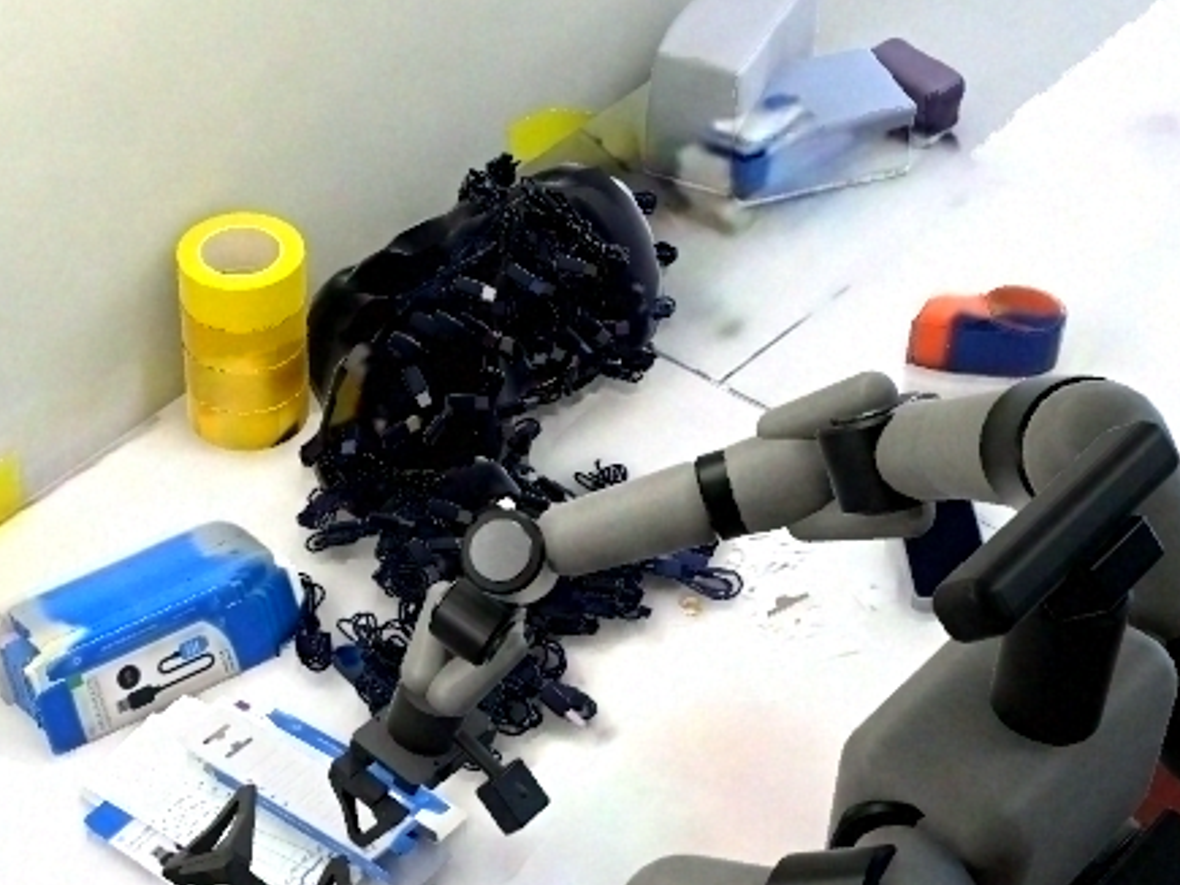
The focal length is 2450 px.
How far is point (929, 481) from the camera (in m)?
1.599
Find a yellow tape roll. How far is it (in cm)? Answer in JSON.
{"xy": [245, 427], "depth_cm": 232.2}
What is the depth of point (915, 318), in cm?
237.0
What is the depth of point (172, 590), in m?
2.094
